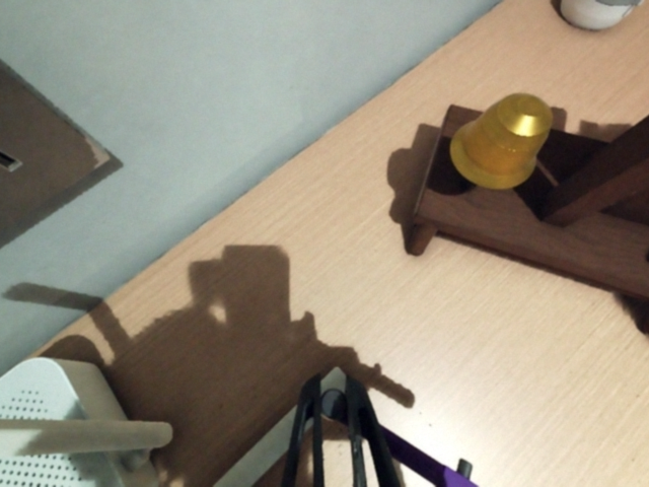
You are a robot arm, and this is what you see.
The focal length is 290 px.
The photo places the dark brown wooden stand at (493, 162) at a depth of 0.144 metres.
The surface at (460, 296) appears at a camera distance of 0.214 metres.
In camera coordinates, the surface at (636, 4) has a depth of 0.261 metres.
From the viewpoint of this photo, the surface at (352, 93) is 0.248 metres away.
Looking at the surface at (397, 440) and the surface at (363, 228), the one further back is the surface at (363, 228).
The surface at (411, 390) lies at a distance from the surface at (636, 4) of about 0.374 metres.
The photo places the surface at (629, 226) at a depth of 0.181 metres.
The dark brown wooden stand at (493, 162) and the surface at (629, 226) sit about 0.111 metres from each other.
